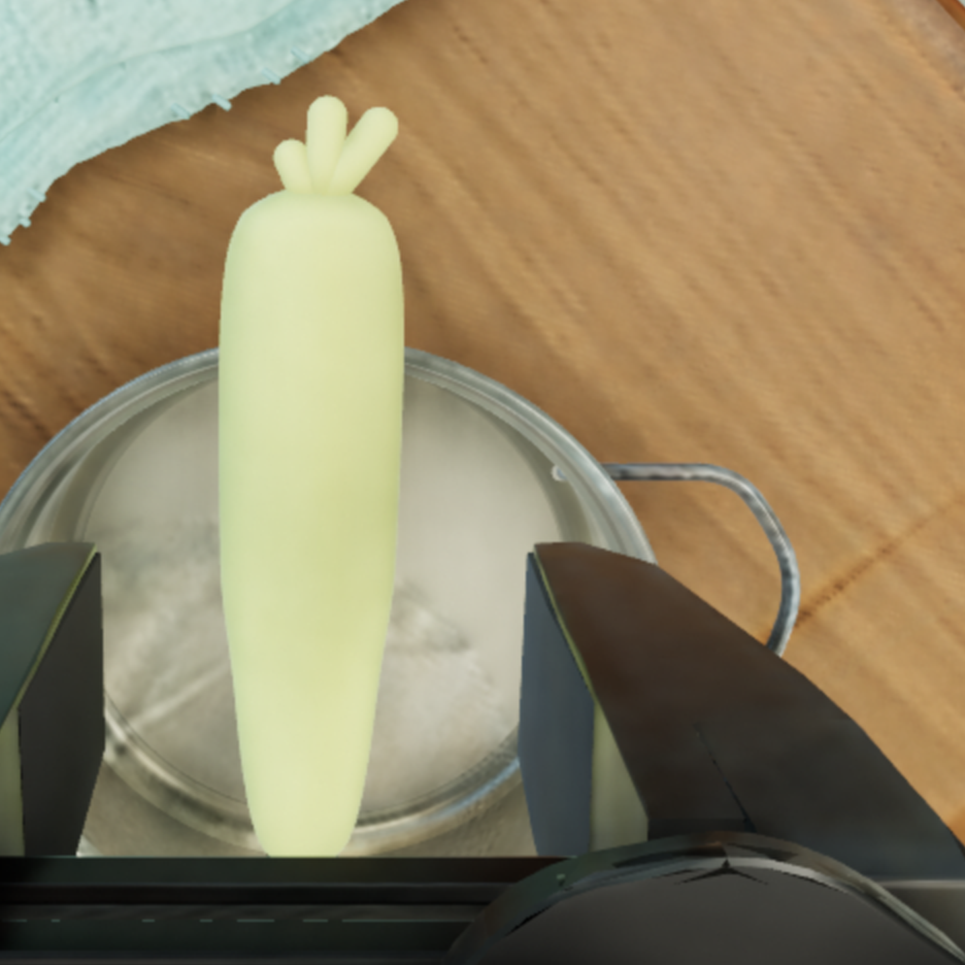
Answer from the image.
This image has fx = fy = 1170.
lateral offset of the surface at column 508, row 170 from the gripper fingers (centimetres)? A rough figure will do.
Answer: right: 3 cm
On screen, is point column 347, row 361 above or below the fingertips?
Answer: above
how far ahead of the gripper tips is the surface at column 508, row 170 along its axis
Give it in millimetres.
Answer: 71 mm
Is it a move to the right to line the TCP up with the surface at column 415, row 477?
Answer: yep
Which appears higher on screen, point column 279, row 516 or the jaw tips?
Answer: point column 279, row 516
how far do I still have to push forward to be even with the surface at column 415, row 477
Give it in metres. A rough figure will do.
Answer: 0.07 m
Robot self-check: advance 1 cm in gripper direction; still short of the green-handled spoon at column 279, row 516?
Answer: yep
